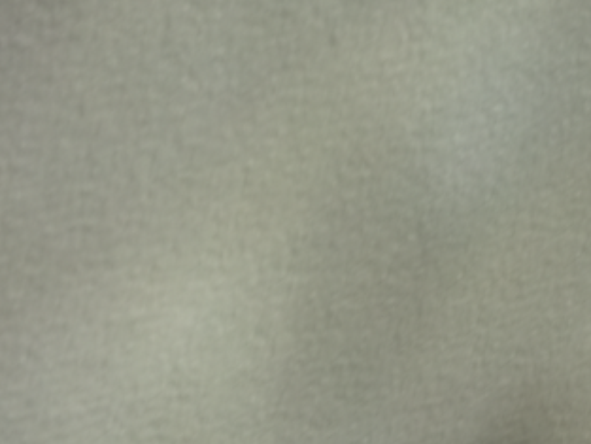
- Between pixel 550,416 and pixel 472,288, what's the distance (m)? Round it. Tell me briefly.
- 0.1 metres or so.
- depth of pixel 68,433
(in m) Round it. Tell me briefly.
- Looks like 1.2 metres.
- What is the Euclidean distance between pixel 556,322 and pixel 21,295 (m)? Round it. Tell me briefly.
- I get 0.3 metres.
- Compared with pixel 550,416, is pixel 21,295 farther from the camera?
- no
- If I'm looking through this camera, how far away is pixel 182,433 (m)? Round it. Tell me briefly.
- Around 1.3 metres.
